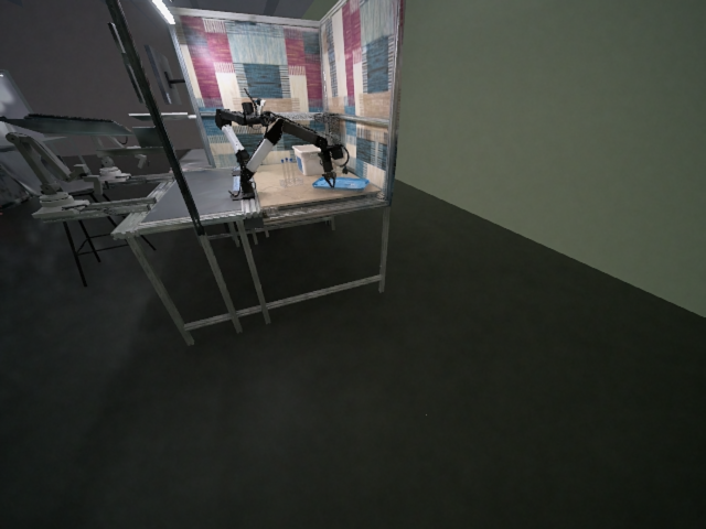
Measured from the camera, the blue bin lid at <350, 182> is 1.61 meters away.
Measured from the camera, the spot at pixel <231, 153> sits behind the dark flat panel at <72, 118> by 1.28 meters.
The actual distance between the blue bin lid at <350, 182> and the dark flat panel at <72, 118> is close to 1.22 meters.
